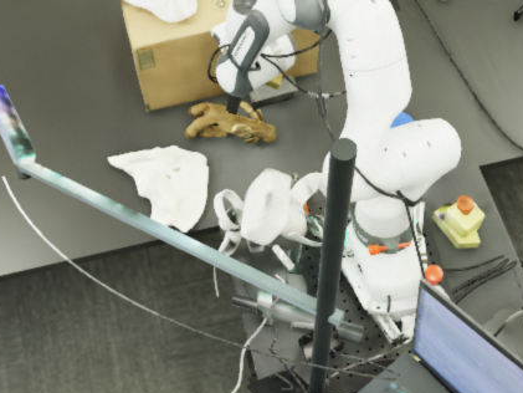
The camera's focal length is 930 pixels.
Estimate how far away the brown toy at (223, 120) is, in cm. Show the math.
Real size: about 19.1 cm
Edges: (196, 118), (271, 125)
Apparent size = sqrt((271 - 196)^2 + (125 - 118)^2) = 75 px
Depth = focal length * real size / apparent size = 930 * 19.1 / 75 = 236.8 cm
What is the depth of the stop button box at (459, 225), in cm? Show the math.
Real size: about 9.1 cm
Edges: (437, 224), (479, 227)
Apparent size = sqrt((479 - 437)^2 + (227 - 224)^2) = 42 px
Depth = focal length * real size / apparent size = 930 * 9.1 / 42 = 201.5 cm
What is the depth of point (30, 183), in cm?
234.7
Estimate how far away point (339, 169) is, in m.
1.09
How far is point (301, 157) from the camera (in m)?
2.34
